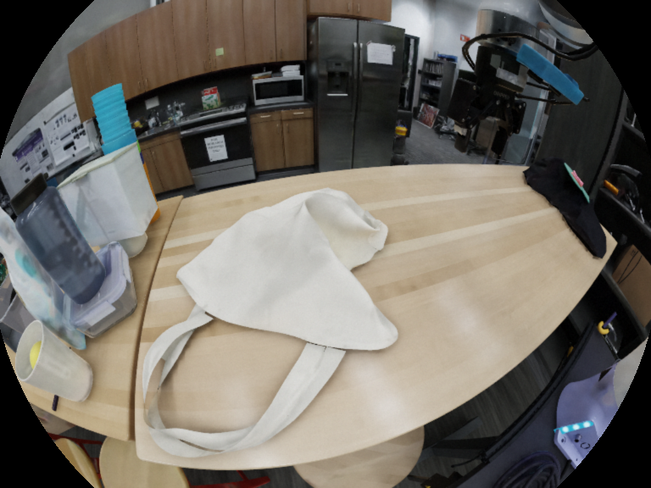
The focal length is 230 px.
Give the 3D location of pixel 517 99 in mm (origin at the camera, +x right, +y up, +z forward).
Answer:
(292, 220, 216)

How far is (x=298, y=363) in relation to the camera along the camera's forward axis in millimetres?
247

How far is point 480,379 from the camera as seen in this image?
0.222 m

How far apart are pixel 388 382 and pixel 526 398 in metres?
1.603

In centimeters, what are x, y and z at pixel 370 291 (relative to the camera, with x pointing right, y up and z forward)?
(6.6, -7.1, 33.6)

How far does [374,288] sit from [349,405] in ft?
0.573

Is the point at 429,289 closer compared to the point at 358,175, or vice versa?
the point at 429,289

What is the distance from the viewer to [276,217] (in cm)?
33.1

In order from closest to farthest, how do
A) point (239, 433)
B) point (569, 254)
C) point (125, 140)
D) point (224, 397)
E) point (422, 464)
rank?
1. point (239, 433)
2. point (224, 397)
3. point (125, 140)
4. point (569, 254)
5. point (422, 464)

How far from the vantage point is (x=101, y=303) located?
226mm

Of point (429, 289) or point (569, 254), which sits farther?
point (569, 254)

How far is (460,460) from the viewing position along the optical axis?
2.250ft

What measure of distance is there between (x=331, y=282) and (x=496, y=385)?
1519mm

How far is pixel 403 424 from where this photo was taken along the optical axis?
19.7 cm

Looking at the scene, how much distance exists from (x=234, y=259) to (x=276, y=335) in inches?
5.39

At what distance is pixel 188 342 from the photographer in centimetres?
26.8

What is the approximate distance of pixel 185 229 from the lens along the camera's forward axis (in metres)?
0.450
